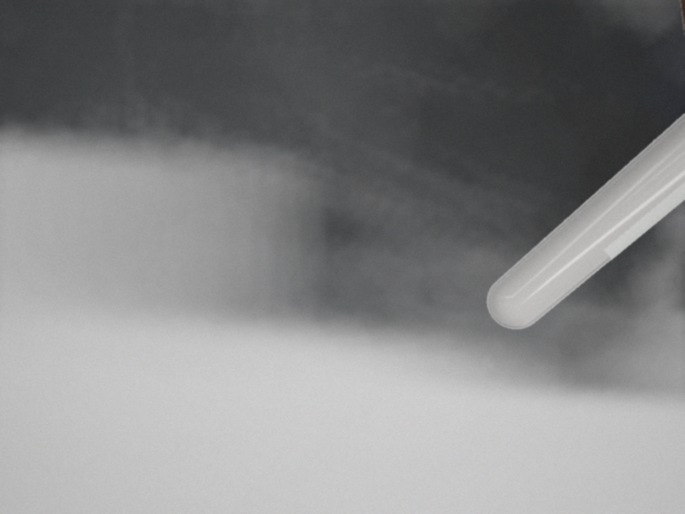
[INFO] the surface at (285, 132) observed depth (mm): 128
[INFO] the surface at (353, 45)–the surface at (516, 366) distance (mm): 103
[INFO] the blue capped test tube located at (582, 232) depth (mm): 120
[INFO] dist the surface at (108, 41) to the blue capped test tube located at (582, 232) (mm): 129
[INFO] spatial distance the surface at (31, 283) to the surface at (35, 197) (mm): 26
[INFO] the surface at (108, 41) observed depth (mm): 122
